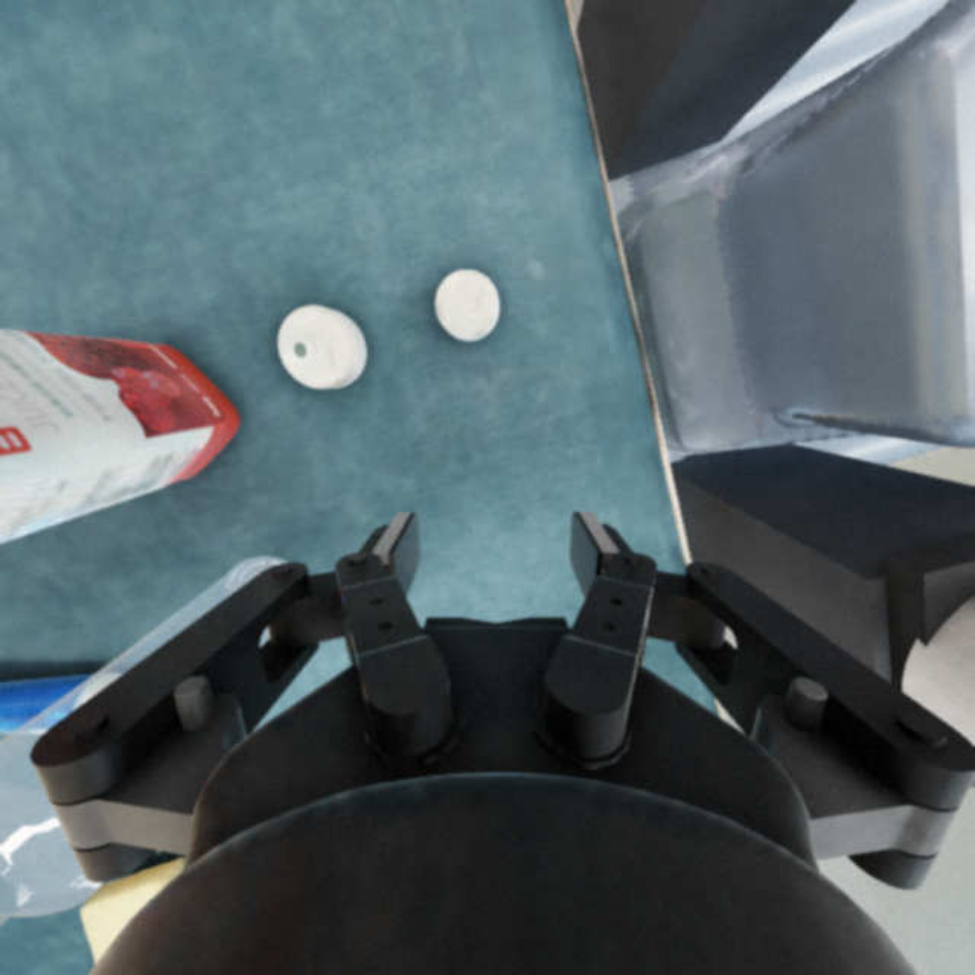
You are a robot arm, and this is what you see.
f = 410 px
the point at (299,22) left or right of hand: left
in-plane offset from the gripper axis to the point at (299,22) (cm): left by 9 / up by 21
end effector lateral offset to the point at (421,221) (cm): left by 4
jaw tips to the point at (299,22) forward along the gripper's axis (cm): 9
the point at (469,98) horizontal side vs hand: left
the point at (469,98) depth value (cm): 19
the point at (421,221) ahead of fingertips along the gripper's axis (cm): 9
